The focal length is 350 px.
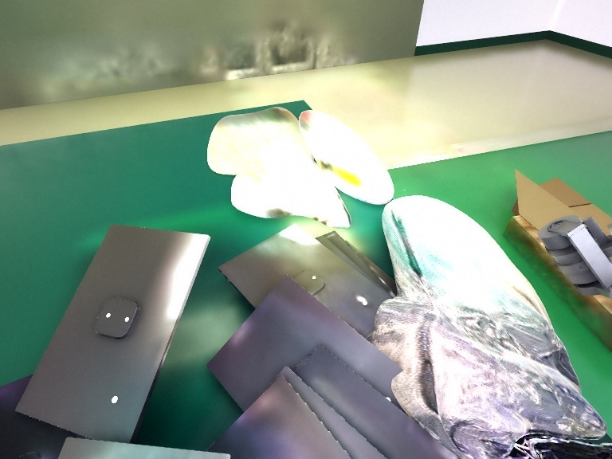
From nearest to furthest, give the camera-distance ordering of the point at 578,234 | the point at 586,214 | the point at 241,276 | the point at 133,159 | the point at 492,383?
the point at 492,383 < the point at 578,234 < the point at 241,276 < the point at 133,159 < the point at 586,214

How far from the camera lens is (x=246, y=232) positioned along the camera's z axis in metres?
1.069

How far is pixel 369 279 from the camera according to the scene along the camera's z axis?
84.3 cm

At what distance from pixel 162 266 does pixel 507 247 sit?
2027 mm

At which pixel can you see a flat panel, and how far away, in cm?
(336, 422), 58.6 cm

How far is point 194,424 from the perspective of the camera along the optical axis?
666mm

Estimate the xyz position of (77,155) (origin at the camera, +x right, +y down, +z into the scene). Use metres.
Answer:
(-0.927, -0.299, 1.426)

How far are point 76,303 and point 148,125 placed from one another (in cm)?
116.0

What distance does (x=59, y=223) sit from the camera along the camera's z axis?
111.0 cm

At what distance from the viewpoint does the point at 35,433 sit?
59.6 cm

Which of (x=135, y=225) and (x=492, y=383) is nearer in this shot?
(x=492, y=383)

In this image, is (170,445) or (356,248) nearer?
(170,445)

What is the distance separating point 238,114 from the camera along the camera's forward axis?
1.708 meters

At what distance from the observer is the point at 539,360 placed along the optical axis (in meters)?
0.634

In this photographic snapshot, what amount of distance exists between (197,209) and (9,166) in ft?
2.792

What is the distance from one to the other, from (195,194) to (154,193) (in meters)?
0.148

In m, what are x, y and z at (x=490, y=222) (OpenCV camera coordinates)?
(1.179, -0.043, 2.246)

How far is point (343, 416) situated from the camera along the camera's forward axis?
0.597m
